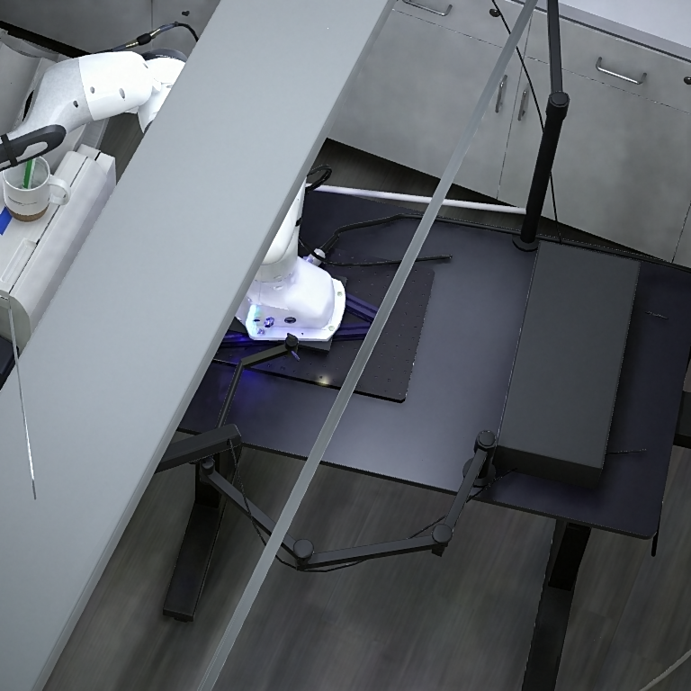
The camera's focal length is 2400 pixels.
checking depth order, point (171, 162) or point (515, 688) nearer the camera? point (171, 162)
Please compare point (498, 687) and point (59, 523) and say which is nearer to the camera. point (59, 523)
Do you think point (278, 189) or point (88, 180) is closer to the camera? point (278, 189)
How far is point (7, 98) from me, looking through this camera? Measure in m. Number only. 4.75
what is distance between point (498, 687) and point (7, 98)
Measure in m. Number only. 1.65
